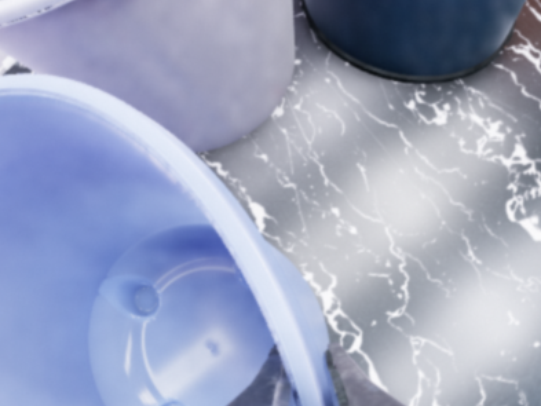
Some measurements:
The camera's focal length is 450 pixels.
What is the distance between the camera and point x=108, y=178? 9.1 inches.
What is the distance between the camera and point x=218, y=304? 14.5 inches.
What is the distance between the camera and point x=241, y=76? 12.3 inches.
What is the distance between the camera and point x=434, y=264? 14.4 inches.
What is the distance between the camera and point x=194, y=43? 9.5 inches.
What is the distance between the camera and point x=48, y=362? 11.8 inches.
